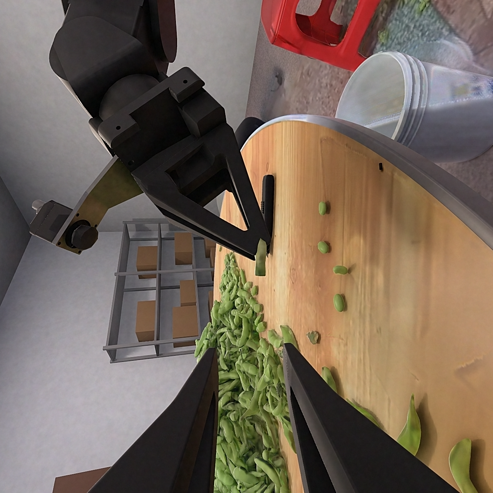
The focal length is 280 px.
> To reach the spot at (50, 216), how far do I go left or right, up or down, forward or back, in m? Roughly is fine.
Left 0.12 m; up 0.03 m; forward 0.09 m.
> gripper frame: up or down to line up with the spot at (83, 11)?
Up.
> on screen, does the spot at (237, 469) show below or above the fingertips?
Below.
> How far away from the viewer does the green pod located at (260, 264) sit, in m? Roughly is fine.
0.17 m.
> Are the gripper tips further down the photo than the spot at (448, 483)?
No.
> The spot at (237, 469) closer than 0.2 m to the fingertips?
No.
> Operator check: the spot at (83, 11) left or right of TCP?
Left.
